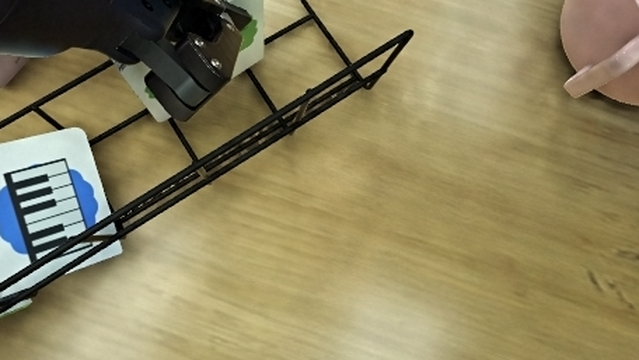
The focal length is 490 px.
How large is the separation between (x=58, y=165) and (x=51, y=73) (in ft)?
0.284

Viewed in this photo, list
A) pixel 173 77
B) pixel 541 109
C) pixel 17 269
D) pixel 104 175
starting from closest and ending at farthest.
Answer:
pixel 173 77
pixel 17 269
pixel 104 175
pixel 541 109

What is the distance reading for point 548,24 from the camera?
1.297ft

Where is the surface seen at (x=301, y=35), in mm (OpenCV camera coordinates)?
(-14, -109, 368)

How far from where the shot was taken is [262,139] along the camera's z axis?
0.350 m

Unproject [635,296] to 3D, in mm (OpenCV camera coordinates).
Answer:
(215, 79, 366)

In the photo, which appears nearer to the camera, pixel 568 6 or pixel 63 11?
pixel 63 11

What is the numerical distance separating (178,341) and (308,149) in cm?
15.7

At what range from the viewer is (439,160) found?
0.365 meters

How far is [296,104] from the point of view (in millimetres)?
242

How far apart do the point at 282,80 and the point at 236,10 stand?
0.111 meters

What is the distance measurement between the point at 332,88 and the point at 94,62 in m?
0.177

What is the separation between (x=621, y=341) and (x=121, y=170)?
360 millimetres

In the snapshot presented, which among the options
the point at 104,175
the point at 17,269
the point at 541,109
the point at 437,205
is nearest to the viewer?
the point at 17,269

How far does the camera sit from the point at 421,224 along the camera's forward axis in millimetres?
355

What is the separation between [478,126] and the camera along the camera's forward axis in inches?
14.69

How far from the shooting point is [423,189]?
36.0 cm

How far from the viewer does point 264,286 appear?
33.3 centimetres

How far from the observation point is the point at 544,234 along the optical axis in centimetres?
36.5

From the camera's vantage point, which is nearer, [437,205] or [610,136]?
[437,205]

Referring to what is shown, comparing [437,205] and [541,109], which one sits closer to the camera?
[437,205]

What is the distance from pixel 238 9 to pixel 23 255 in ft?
0.632

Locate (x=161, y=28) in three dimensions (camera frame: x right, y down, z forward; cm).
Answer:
(-5.6, -5.4, 16.7)
